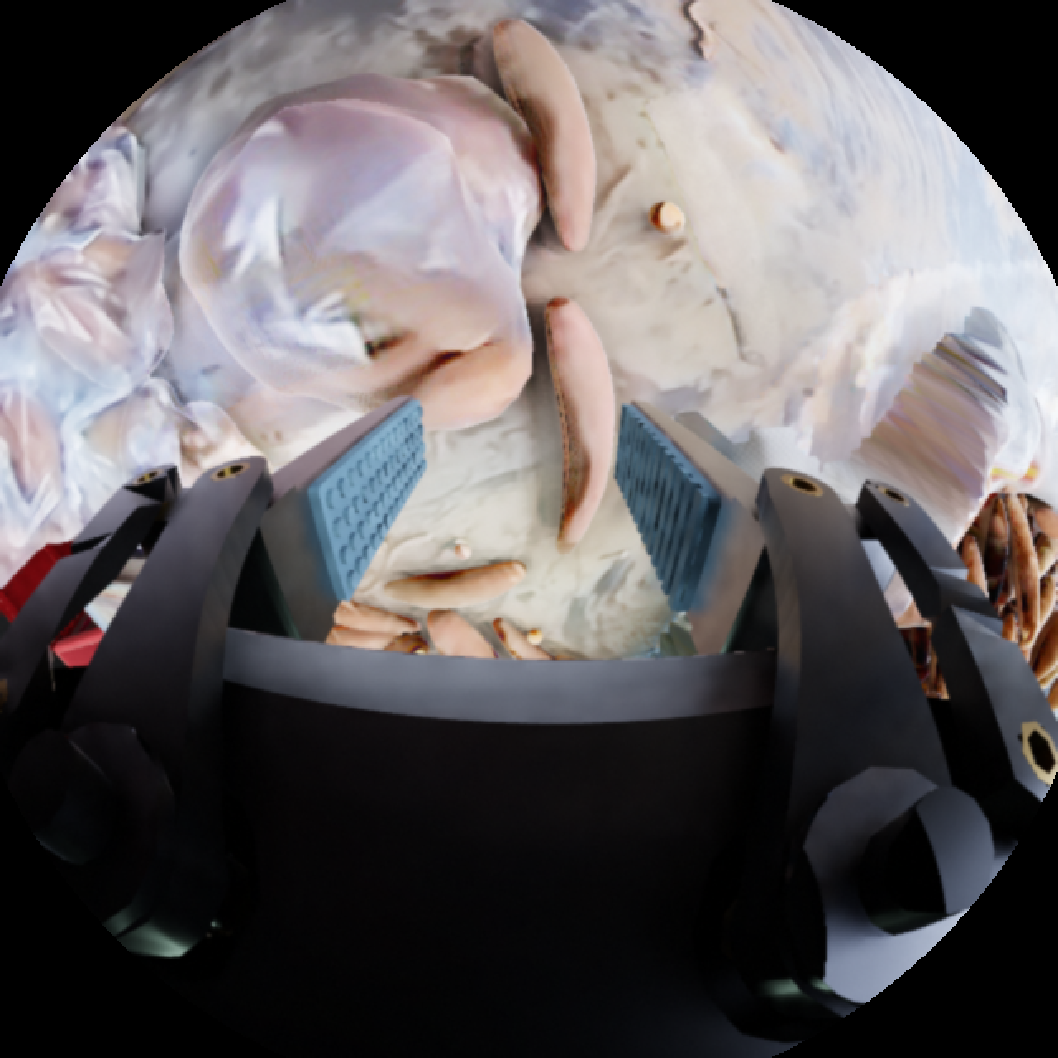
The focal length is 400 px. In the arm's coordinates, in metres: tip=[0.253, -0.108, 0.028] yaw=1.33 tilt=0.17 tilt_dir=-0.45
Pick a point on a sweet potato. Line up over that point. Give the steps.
Sweet potato: at (569, 147)
Spot straight below the gripper: (534, 348)
Offset right in the picture ≈ 0.012 m
Offset up in the picture ≈ 0.098 m
Picture right, in the arm's axes = (cos(yaw), sin(yaw)) = (cos(1.33), sin(1.33)) = (0.238, 0.971)
Picture up, in the arm's axes = (-sin(yaw), cos(yaw)) = (-0.971, 0.238)
Move = offset right * picture right + offset up * picture up = 0.012 * (0.238, 0.971) + 0.098 * (-0.971, 0.238) = (-0.092, 0.035) m
Target = tip + move = (0.253, -0.108) + (-0.092, 0.035) = (0.161, -0.073) m
Length of the move = sqrt((-0.092)^2 + 0.035^2) = 0.098 m
Lined up already (within 0.02 m)? 0.098 >= 0.02, so no
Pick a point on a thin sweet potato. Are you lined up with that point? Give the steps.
Thin sweet potato: at (518, 642)
Spot straight below the gripper: (534, 348)
Offset right in the picture ≈ -0.006 m
Offset up in the picture ≈ -0.230 m
Picture right, in the arm's axes = (cos(yaw), sin(yaw)) = (cos(1.33), sin(1.33)) = (0.238, 0.971)
Picture up, in the arm's axes = (-sin(yaw), cos(yaw)) = (-0.971, 0.238)
Move = offset right * picture right + offset up * picture up = -0.006 * (0.238, 0.971) + (-0.230) * (-0.971, 0.238) = (0.222, -0.061) m
Target = tip + move = (0.253, -0.108) + (0.222, -0.061) = (0.475, -0.169) m
Length of the move = sqrt(0.222^2 + (-0.061)^2) = 0.230 m
Lined up (within 0.02 m)? 0.230 >= 0.02, so no
